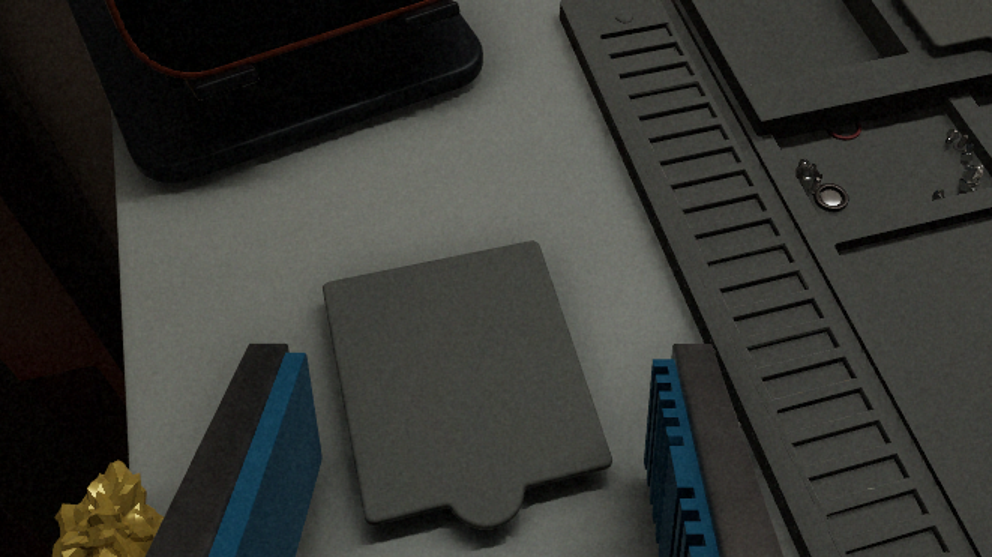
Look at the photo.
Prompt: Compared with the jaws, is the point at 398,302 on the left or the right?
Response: left

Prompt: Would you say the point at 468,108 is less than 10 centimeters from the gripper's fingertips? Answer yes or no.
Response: Yes.

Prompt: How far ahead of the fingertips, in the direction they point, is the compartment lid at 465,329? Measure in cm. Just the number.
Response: 2.2

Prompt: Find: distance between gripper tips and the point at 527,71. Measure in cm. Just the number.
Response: 9.2

